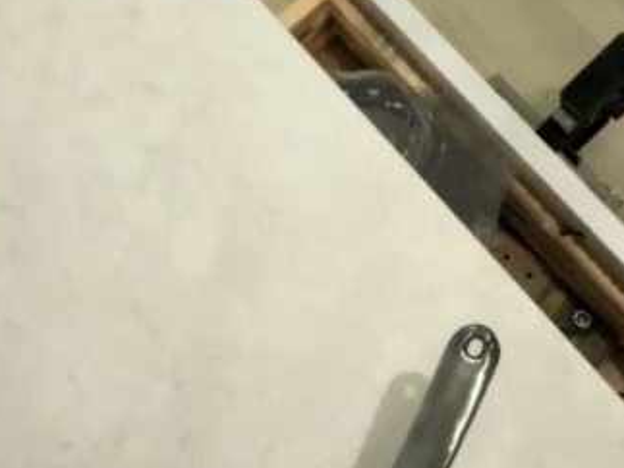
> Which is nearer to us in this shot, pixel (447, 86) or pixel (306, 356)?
The closer one is pixel (306, 356).
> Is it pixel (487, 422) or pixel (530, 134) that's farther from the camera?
My answer is pixel (530, 134).
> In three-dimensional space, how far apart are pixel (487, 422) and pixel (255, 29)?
About 11.4in apart.
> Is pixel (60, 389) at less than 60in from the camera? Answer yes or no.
yes
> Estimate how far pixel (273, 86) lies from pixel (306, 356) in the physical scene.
It comes to 6.9in.
